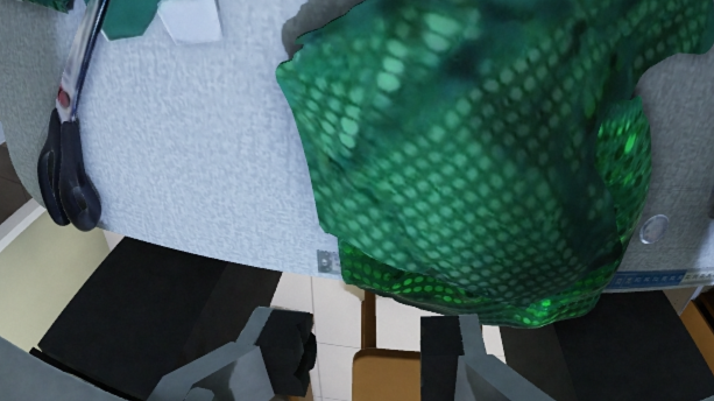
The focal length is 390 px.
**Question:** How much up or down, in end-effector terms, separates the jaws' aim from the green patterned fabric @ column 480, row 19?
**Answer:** Jog 9 centimetres up.

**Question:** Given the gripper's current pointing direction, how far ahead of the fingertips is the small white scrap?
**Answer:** 11 centimetres forward.

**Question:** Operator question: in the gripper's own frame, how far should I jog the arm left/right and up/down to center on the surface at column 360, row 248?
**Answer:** It's 2 centimetres left and 3 centimetres down in the gripper's frame.

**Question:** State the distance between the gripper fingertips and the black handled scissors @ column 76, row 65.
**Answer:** About 25 centimetres from the black handled scissors.

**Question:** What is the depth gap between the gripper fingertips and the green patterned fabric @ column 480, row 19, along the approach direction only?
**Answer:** 8 centimetres ahead.

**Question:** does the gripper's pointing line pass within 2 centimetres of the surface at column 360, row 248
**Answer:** No

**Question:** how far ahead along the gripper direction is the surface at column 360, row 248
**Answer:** 10 centimetres in the pointing direction.

